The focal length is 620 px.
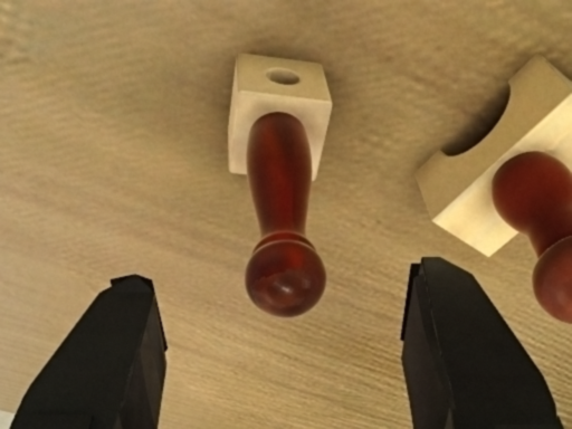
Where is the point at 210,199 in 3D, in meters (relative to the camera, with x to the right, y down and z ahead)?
(-0.029, -0.006, 0.241)

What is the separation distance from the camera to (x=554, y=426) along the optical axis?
0.304 ft

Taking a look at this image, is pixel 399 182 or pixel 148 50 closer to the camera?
pixel 148 50

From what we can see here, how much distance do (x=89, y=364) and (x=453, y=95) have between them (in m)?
0.161

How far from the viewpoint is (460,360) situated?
0.101 metres

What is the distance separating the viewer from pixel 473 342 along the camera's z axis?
105 mm

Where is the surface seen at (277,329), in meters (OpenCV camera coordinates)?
(-0.004, 0.053, 0.287)

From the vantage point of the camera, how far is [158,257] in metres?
0.258

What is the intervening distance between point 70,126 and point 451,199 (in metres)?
0.135

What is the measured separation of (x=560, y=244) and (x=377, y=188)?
0.291ft

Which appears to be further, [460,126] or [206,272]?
[206,272]

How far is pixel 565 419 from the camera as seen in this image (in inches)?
13.42

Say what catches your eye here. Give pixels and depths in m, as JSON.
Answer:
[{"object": "wooden cube block", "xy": [292, 80], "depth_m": 0.200}, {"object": "dark red pin", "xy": [273, 286], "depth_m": 0.132}]

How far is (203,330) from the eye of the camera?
28.6 cm

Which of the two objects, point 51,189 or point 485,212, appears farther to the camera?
point 51,189

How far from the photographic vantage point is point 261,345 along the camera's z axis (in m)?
0.294

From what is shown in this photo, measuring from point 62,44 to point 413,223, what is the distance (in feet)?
0.484

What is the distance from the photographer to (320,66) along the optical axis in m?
0.205
